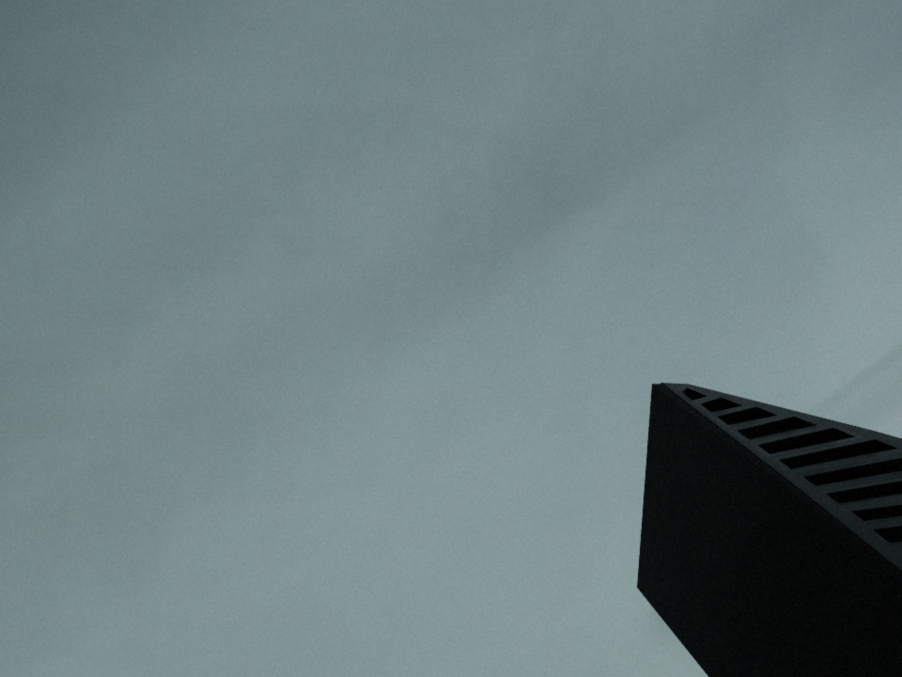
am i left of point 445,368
yes
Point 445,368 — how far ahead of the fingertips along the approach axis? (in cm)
7.8
